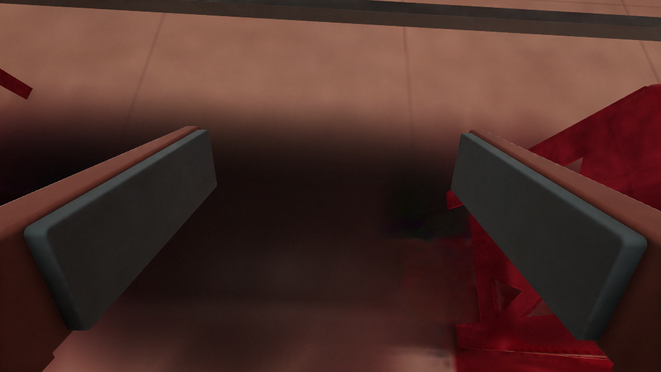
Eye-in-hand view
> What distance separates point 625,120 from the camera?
Measured from the camera, point 625,120 is 36.4 centimeters away.
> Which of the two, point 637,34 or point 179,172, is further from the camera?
Ranking point 637,34 and point 179,172 by depth, the farther comes out as point 637,34.
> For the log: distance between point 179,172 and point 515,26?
Point 179,172 and point 515,26 are 96.0 centimeters apart.
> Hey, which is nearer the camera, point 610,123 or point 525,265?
Checking point 610,123 against point 525,265, the one with less depth is point 525,265.
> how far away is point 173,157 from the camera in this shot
The distance from the camera to point 173,157 is 7.5 centimeters.
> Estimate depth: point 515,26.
The distance from the camera to point 515,26 comes out to 78.2 centimeters.
